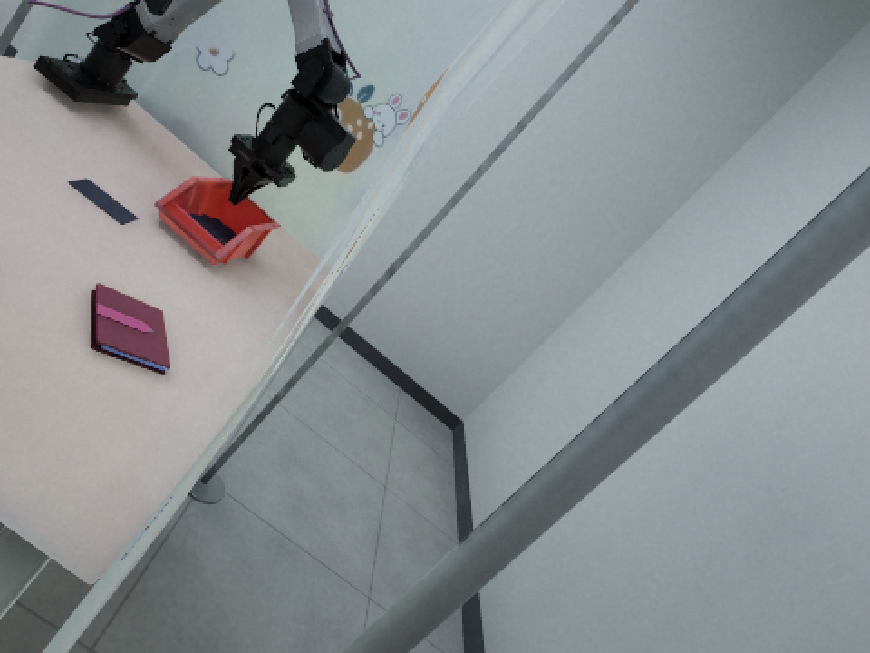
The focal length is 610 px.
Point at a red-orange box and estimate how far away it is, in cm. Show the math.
Pixel: (196, 189)
Endpoints: (179, 185), (254, 251)
Apparent size = √((254 − 179)² + (251 − 185)²) = 100 px
True size ≈ 17.2 cm
Distance from the camera = focal length × true size ÷ apparent size = 610 × 17.2 ÷ 100 = 104.9 cm
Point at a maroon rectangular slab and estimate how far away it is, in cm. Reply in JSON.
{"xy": [125, 331], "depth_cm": 63.9}
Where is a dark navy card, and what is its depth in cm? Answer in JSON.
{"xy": [84, 187], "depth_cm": 83.7}
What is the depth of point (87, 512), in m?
0.459
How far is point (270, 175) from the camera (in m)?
0.975
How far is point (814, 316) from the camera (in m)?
1.738
